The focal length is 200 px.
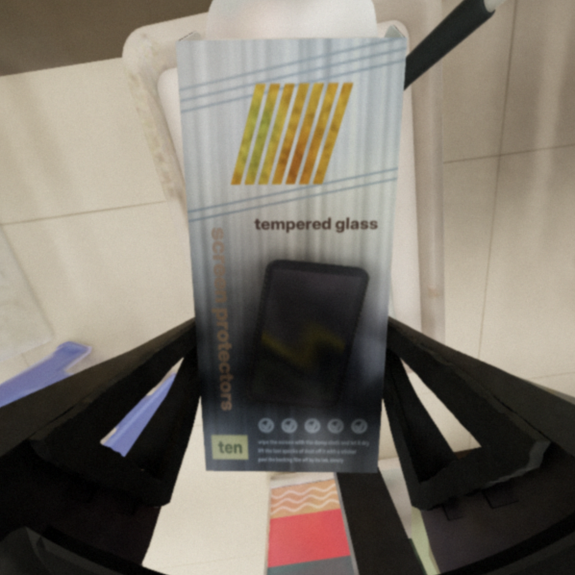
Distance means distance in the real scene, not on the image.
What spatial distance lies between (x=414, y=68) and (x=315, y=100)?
0.579 feet

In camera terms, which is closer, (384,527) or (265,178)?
(265,178)

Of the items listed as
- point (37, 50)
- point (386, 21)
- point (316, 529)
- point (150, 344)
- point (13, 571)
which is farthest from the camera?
point (316, 529)

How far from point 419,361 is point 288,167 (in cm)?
8.1

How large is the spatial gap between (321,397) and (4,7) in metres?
0.66

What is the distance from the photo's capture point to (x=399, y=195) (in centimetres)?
24.6

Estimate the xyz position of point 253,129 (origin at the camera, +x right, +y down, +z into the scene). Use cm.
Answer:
(-1.2, -5.8, 7.6)

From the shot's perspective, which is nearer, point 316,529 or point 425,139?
point 425,139

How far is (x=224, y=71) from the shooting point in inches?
2.92

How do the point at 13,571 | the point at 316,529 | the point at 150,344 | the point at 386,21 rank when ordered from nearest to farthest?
the point at 13,571 < the point at 150,344 < the point at 386,21 < the point at 316,529

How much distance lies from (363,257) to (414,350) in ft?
0.12

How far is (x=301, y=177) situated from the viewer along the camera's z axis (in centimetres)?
7.7

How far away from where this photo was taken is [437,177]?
0.724 ft

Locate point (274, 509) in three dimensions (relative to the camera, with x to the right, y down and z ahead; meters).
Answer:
(-0.032, 0.629, 0.533)

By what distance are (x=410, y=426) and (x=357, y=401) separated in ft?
0.07

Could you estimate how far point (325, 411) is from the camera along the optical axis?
8.6 centimetres

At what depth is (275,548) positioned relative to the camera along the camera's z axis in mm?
459

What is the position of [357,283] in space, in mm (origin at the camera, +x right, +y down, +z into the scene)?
(29, -1, 80)

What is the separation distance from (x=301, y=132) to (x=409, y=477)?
13.1cm

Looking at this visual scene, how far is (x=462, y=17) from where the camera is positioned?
5.30 inches

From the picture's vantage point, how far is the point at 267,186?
7.7 centimetres

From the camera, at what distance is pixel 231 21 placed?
9.3 centimetres

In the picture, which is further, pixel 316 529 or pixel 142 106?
pixel 316 529
